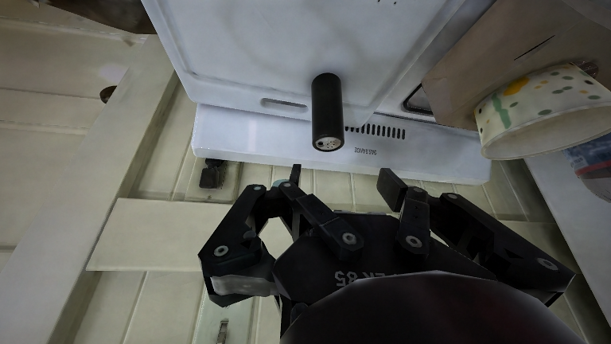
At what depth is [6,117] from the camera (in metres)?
0.421

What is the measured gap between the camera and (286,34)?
0.187 metres

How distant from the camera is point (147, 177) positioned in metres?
0.315

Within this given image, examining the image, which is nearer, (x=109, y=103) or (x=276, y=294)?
(x=276, y=294)

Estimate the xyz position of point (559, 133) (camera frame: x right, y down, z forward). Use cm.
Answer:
(26.2, -4.0, 18.4)

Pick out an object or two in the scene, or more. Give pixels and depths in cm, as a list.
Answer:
- black power plug (211,172): 30.4 cm
- spotted container (527,118): 15.1 cm
- black cylinder shaker (321,103): 20.9 cm

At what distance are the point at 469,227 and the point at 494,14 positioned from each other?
215 mm

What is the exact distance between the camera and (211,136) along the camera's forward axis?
291mm

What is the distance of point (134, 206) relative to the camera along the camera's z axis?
0.276 meters

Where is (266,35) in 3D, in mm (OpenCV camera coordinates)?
(-42, -144, 188)

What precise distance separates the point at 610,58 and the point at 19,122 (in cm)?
96.5

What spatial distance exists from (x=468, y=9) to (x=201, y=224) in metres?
0.443

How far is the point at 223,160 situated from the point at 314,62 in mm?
227

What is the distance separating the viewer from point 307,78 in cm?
23.4

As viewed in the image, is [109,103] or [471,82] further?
[109,103]

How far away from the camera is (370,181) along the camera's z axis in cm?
38.4

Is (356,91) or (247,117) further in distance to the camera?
(247,117)

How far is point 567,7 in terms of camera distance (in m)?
0.126
